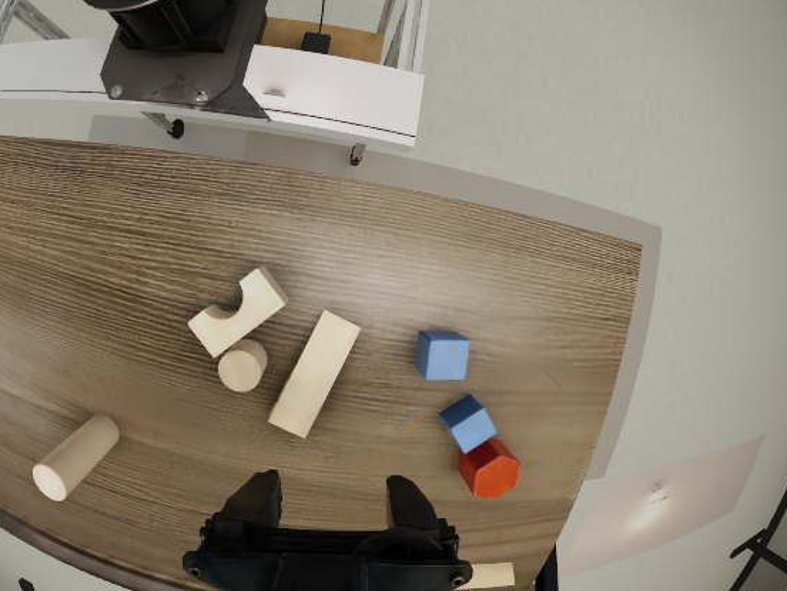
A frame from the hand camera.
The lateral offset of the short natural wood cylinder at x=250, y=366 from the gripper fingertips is 5.7 cm to the left.
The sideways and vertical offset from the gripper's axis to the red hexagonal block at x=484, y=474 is 10.4 cm to the right and 3.7 cm down.
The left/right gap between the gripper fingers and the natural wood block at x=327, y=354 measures 0.9 cm to the left.
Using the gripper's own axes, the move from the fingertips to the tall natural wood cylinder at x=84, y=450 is 18.3 cm to the left, 2.1 cm down and 4.4 cm forward.
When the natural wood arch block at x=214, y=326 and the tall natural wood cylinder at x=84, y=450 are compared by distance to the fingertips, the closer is the natural wood arch block.
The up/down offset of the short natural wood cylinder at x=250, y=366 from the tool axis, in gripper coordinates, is 5.1 cm up.
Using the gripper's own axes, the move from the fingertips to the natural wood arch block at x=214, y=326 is 8.0 cm to the left, 7.6 cm up and 6.5 cm forward.
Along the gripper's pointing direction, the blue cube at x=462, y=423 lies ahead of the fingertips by 8.7 cm.
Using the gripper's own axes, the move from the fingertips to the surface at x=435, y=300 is 6.8 cm to the right, 9.2 cm up and 10.5 cm forward.
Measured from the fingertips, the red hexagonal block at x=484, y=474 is 13.7 cm away.
